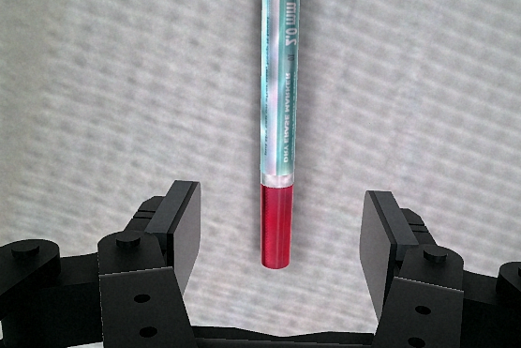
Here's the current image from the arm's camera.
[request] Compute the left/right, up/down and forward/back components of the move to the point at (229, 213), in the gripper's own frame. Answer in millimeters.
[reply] 28 mm left, 45 mm down and 111 mm forward
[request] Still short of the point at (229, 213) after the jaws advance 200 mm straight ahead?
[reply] no
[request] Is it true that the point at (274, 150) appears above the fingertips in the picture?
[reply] yes
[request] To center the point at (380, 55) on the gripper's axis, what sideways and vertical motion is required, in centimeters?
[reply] 4.5 cm right and 3.2 cm up
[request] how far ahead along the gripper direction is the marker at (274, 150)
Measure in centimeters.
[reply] 9.5 cm
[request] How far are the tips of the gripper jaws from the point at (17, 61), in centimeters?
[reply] 16.6 cm
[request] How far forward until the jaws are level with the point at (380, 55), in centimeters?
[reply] 11.2 cm
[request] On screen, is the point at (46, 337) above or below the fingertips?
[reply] below
